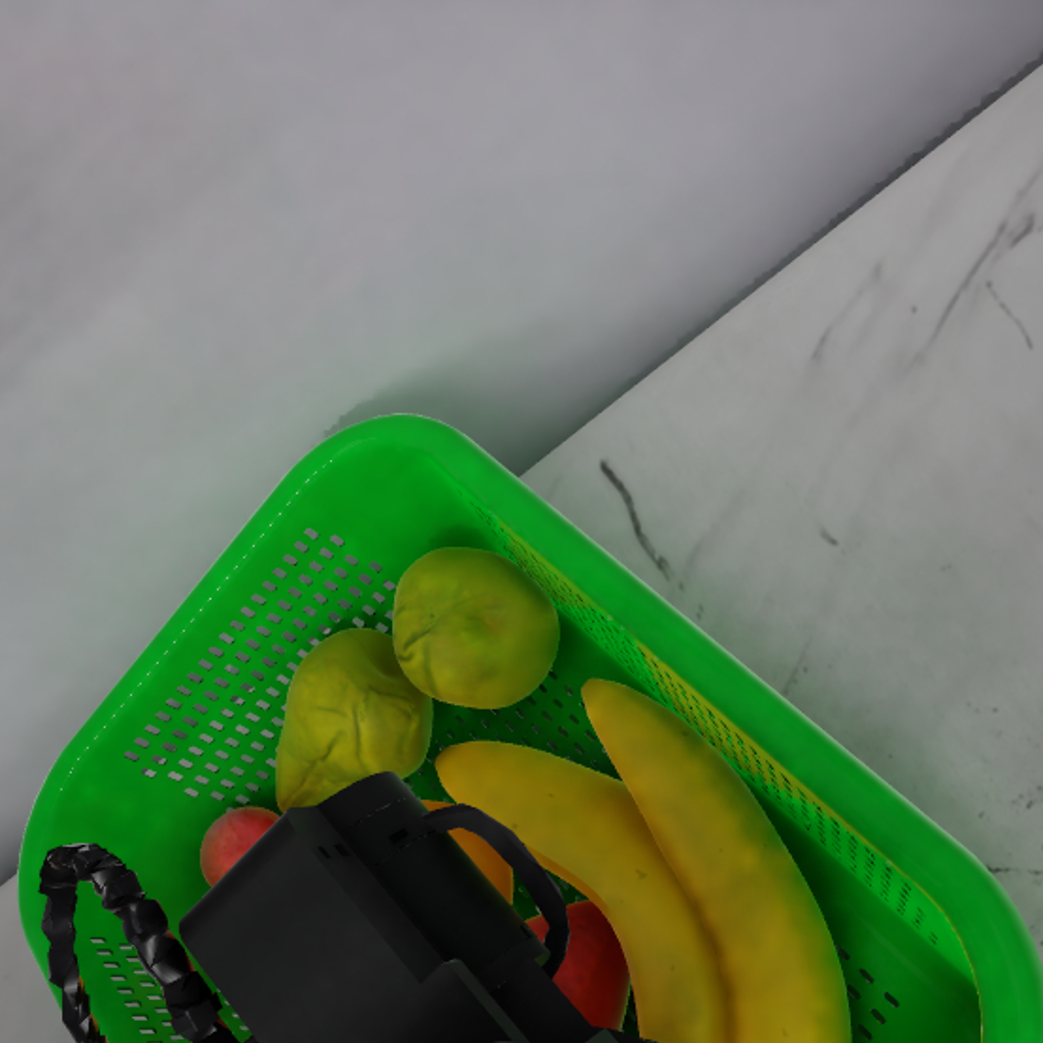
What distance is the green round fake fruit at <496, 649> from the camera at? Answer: 552 mm.
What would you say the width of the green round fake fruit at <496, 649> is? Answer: 70 mm.
